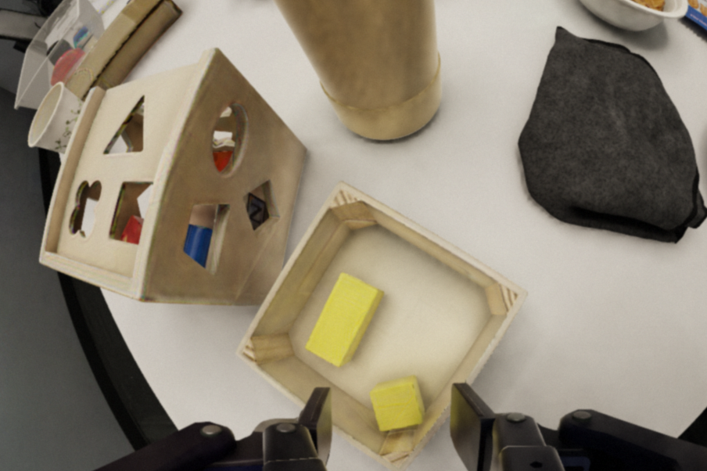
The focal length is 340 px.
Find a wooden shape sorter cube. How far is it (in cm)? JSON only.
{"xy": [177, 155], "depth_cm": 13.8}
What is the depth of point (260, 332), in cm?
21.4
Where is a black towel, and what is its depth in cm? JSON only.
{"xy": [639, 156], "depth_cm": 17.3}
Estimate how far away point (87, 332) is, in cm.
125.9
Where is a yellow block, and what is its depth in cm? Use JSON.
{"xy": [346, 327], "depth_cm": 22.2}
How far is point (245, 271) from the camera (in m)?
0.218
